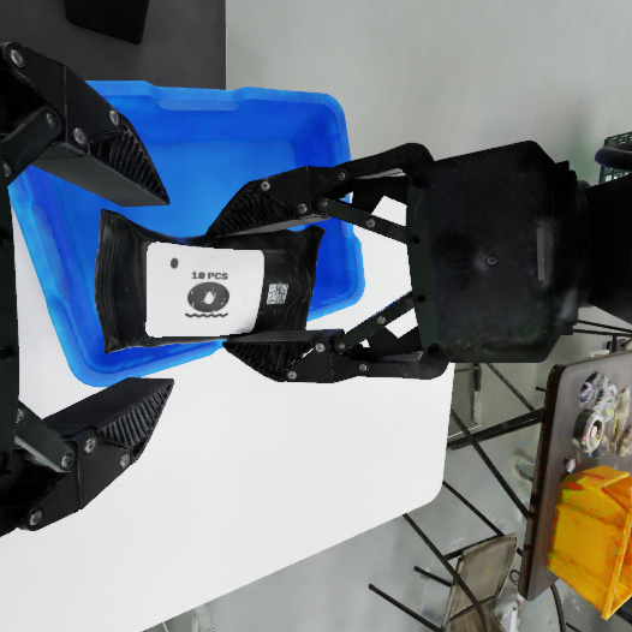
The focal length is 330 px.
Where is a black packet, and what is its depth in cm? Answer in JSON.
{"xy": [234, 276], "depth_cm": 18.8}
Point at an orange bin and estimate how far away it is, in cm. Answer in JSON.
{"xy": [588, 507], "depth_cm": 94.9}
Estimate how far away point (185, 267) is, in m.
0.175
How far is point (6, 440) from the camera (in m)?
0.069
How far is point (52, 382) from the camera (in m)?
0.333
